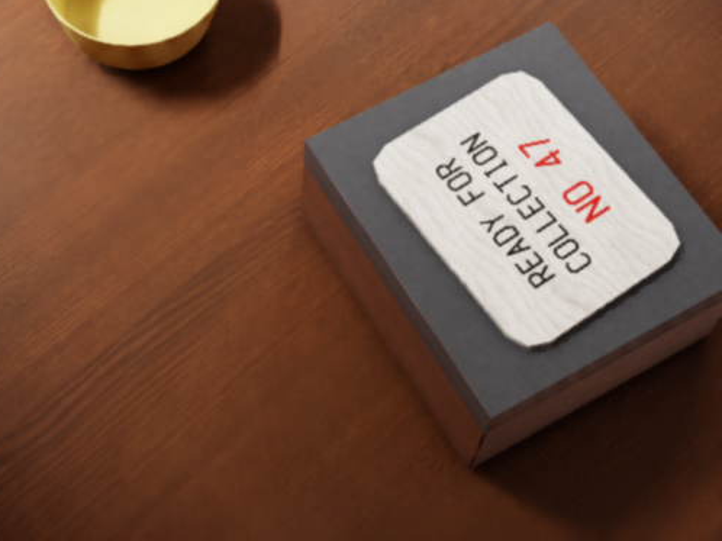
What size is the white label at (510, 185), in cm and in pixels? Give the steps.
Actual size ≈ 14.4 cm
Edge pixels: (447, 108), (608, 304)
Apparent size = √((608 − 447)² + (304 − 108)²) = 254 px
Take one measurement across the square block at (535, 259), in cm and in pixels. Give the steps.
Actual size ≈ 20.3 cm
Edge pixels: (420, 84), (617, 385)
Apparent size = √((617 − 420)² + (385 − 84)²) = 360 px
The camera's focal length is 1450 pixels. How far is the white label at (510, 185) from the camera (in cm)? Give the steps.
Distance = focal length × actual size / apparent size = 1450 × 14.4 / 254 = 82.2 cm
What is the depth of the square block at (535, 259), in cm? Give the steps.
Distance = focal length × actual size / apparent size = 1450 × 20.3 / 360 = 81.8 cm
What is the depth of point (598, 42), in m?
0.961
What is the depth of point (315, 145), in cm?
82.0
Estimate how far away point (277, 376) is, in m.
0.845
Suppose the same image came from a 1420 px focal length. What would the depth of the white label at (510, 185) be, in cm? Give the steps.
Distance = focal length × actual size / apparent size = 1420 × 14.4 / 254 = 80.5 cm
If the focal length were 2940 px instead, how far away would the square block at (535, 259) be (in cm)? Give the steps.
Distance = focal length × actual size / apparent size = 2940 × 20.3 / 360 = 165.8 cm
